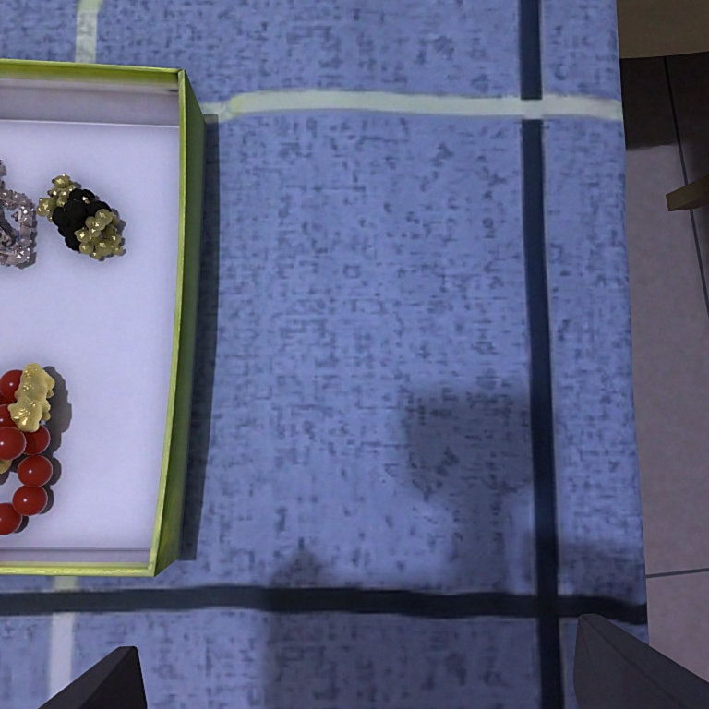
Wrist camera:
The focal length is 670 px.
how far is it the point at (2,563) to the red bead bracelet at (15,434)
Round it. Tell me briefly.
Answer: roughly 4 centimeters
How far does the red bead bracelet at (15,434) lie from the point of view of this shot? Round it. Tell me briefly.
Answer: Approximately 21 centimeters.
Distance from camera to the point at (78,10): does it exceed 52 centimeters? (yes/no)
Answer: No.
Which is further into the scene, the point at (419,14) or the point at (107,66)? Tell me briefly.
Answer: My answer is the point at (419,14).
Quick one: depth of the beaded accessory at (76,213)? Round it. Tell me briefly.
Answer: Roughly 22 centimeters.
